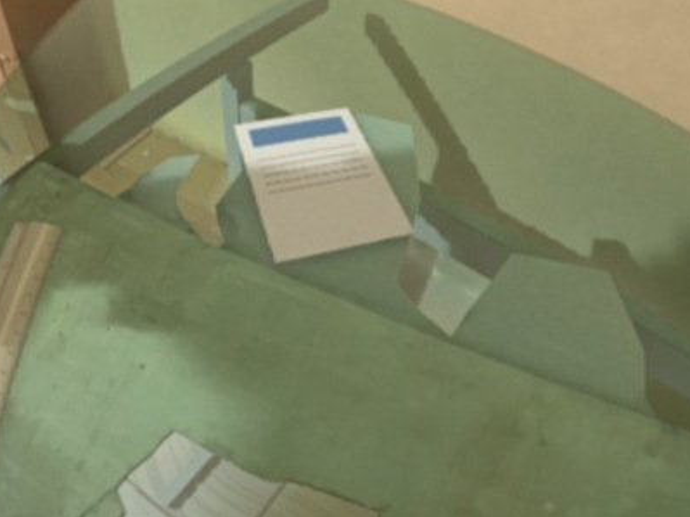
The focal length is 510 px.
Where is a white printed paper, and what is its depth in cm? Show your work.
Location: (305, 204)
Edges: (254, 195), (380, 166)
Apparent size = sqrt((380 - 254)**2 + (195 - 166)**2) = 129 px
Actual size ~ 7.0 cm
Depth = focal length * actual size / apparent size = 510 * 7.0 / 129 = 27.7 cm
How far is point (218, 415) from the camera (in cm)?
18.3
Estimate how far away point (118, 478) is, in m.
0.164
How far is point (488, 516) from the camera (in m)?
0.161
